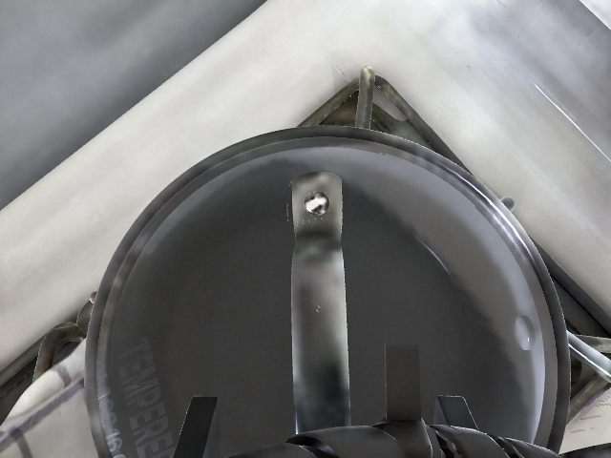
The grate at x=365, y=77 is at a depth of 12.4 inches.
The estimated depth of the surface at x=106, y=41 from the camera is 13.3 inches.
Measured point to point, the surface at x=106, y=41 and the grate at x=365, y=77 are 5.9 inches apart.
